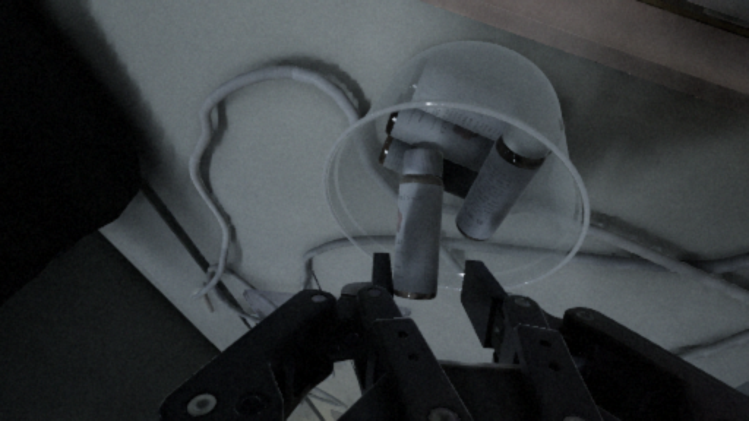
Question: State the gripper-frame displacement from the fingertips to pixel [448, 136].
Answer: right by 15 mm, then up by 62 mm, then forward by 37 mm

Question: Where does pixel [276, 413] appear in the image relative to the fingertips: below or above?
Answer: below

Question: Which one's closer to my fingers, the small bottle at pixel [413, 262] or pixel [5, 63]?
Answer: the small bottle at pixel [413, 262]

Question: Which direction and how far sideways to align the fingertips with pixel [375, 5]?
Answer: left by 23 mm

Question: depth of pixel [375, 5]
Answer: approximately 175 mm

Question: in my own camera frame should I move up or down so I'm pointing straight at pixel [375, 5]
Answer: up

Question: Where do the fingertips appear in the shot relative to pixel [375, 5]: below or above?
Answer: below

